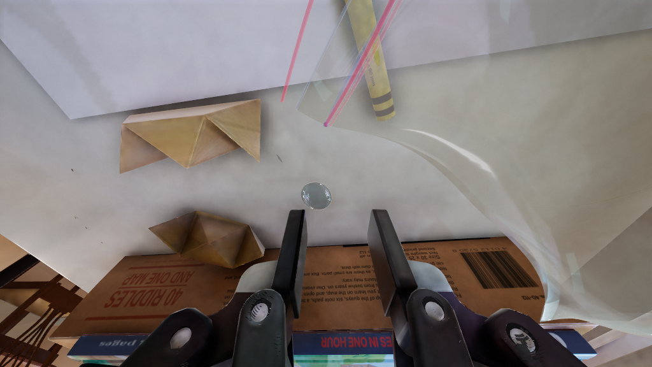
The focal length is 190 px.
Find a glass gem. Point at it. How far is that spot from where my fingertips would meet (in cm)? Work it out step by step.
Where the fingertips would meet: at (337, 223), depth ~ 9.6 cm
Glass gem: at (318, 190), depth ~ 10.4 cm
Forward = object depth - fingertip depth = 10.4 - 9.6 = 0.8 cm
Right of the fingertips ~ -1.0 cm
Down from the fingertips ~ -1.6 cm
Straight-line distance = sqrt(forward**2 + right**2 + down**2) = sqrt(0.8**2 + (-1.0)**2 + (-1.6)**2) = 2.0 cm
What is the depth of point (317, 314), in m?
0.105
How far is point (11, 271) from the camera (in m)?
0.455
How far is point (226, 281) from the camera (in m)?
0.125
